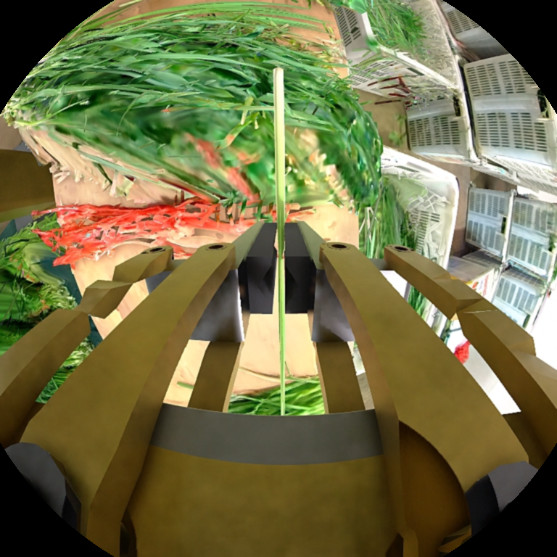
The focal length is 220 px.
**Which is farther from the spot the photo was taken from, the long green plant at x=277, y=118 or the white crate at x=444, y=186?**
the white crate

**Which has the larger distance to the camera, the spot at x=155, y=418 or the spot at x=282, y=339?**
the spot at x=282, y=339

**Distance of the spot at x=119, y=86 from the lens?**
0.104m

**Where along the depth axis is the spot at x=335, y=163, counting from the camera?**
0.245m

